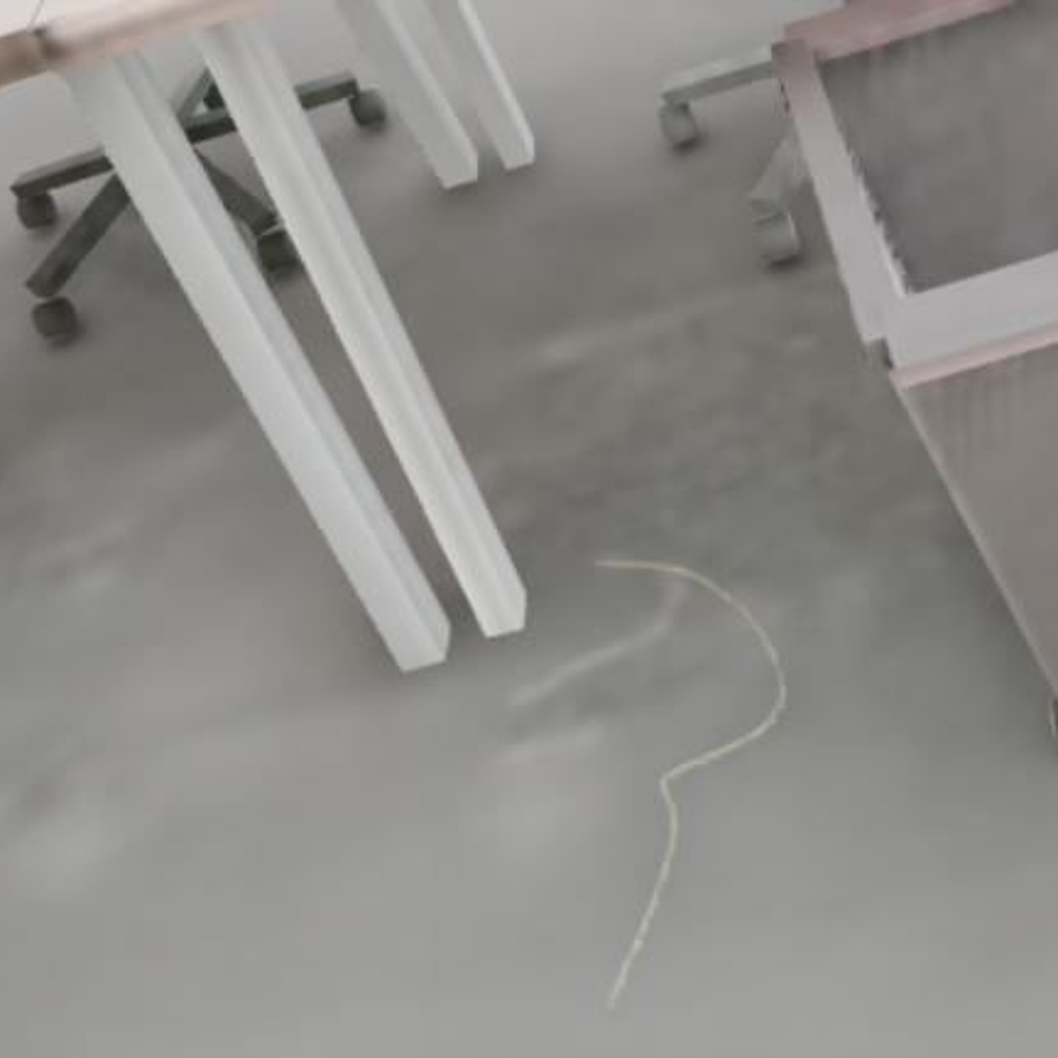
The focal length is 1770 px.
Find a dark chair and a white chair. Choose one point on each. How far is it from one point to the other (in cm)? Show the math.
Dark chair: pixel (62, 268), depth ≈ 245.0 cm
White chair: pixel (679, 108), depth ≈ 233.3 cm
Offset across the image ≈ 87.9 cm
Depth offset = 245.0 − 233.3 = 11.7 cm
Total distance = √(offset across the image² + depth offset²) = √(87.9² + 11.7²) = 88.7 cm
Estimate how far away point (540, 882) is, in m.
1.573
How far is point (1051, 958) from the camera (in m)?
1.376
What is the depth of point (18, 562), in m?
2.144
